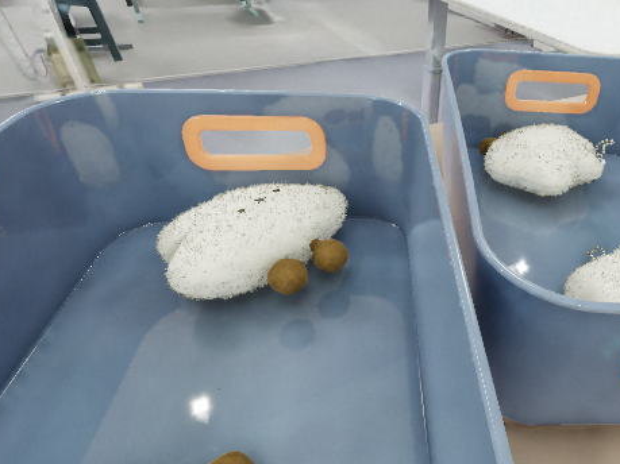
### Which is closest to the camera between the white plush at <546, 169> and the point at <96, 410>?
The point at <96, 410>.

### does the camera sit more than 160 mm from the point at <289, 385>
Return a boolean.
True

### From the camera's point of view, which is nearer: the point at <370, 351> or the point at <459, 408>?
The point at <459, 408>.

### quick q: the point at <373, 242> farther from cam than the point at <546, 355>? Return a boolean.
True

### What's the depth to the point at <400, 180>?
275 mm.

